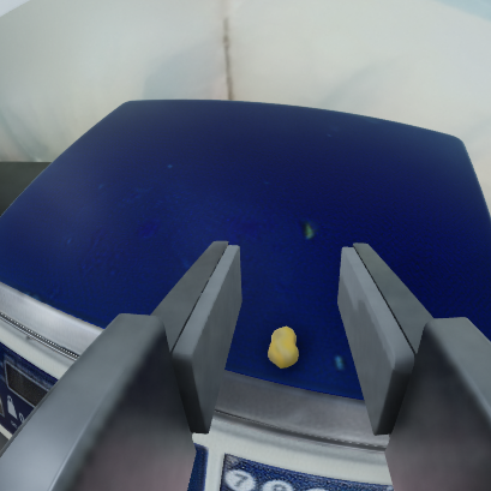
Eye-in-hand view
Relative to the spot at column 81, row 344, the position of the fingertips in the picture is higher.
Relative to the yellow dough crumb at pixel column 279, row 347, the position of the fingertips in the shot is higher.
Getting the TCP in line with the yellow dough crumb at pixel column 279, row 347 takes 0.4 centimeters left and 3.2 centimeters down.
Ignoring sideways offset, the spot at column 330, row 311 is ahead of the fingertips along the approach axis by 2.7 centimeters.
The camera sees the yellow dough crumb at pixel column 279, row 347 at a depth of 10.8 centimeters.
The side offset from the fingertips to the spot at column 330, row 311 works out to 1.6 centimeters right.
